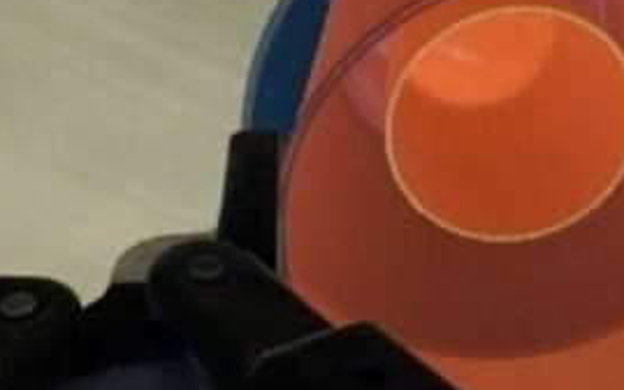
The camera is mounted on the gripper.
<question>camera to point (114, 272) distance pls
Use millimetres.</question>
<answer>Roughly 129 mm.</answer>
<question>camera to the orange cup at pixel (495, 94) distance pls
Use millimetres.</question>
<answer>Roughly 235 mm.</answer>
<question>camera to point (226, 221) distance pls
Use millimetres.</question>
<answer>Roughly 133 mm.</answer>
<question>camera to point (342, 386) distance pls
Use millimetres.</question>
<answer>Roughly 92 mm.</answer>
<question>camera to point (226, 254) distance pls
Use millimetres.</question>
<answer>Roughly 120 mm.</answer>
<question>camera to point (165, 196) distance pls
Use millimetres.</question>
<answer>Roughly 325 mm.</answer>
